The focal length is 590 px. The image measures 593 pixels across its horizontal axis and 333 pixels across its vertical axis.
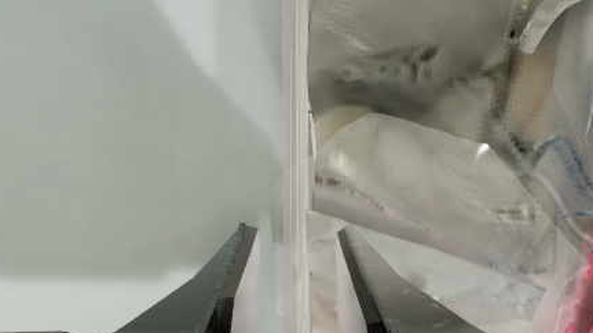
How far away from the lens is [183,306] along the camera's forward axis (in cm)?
9.3

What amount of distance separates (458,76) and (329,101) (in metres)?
0.034

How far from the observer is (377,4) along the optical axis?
143mm

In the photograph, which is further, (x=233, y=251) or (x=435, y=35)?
(x=435, y=35)

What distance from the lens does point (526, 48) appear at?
0.473 feet

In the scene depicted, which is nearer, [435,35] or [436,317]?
[436,317]

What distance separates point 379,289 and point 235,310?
0.024 meters

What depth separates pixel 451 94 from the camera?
152mm

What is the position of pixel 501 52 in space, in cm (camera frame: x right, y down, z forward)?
(5.3, -2.9, 15.0)

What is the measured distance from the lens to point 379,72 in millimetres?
150

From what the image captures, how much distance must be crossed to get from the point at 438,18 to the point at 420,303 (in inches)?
3.16

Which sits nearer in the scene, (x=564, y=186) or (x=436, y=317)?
(x=436, y=317)

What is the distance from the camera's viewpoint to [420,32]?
14.6 centimetres

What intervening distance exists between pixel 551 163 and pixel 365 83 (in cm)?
5.3

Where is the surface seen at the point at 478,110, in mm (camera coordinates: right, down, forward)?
(48, -15, 154)

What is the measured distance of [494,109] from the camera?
15.3cm

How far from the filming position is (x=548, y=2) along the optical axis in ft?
0.454
